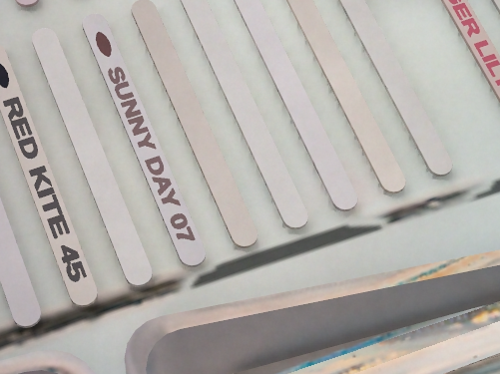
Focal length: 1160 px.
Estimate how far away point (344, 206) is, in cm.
43.2
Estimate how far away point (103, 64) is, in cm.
44.8
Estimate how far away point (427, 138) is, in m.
0.45
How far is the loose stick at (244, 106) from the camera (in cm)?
46.4
